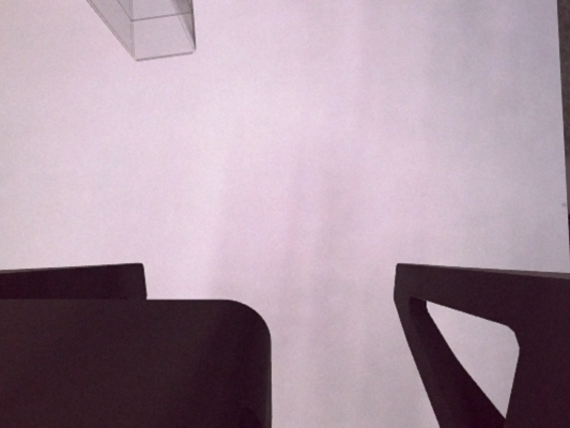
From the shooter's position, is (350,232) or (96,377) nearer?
(96,377)

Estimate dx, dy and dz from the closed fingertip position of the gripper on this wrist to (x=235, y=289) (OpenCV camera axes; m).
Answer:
(-0.032, 0.033, 0.135)

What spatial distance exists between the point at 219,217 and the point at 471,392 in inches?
8.29

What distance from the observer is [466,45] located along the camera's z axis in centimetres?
28.7

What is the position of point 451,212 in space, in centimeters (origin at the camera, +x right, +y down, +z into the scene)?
(12.7, -0.1, 26.1)

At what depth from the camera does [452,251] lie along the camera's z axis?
0.839ft

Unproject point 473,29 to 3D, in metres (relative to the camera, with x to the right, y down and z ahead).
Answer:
(0.159, -0.156, 0.290)

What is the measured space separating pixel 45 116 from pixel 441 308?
355mm

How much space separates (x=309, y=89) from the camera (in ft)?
0.938

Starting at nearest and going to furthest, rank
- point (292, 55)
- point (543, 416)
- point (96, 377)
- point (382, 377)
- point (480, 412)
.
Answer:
point (96, 377) → point (543, 416) → point (480, 412) → point (382, 377) → point (292, 55)

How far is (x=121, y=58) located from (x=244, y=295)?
0.231 meters

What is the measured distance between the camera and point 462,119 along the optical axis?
27.5 centimetres

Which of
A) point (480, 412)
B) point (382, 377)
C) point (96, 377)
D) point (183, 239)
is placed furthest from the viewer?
point (183, 239)

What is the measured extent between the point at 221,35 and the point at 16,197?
218mm

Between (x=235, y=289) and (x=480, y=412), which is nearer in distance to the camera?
(x=480, y=412)

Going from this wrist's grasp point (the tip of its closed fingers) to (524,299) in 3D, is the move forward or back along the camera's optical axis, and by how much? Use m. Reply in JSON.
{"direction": "back", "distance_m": 0.064}

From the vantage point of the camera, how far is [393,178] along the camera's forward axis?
0.881ft

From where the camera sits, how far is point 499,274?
0.066 m

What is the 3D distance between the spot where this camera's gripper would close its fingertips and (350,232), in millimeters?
150

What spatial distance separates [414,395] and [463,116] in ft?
0.707

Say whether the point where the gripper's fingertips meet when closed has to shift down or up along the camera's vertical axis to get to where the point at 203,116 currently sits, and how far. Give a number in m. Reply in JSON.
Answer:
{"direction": "up", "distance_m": 0.106}

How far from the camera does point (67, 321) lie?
0.130 ft

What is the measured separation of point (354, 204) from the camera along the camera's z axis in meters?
0.266

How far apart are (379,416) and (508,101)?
0.859 feet

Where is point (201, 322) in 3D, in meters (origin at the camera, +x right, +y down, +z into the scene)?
(-0.009, 0.012, 0.038)

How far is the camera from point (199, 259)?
26.3cm

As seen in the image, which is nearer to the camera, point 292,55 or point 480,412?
point 480,412
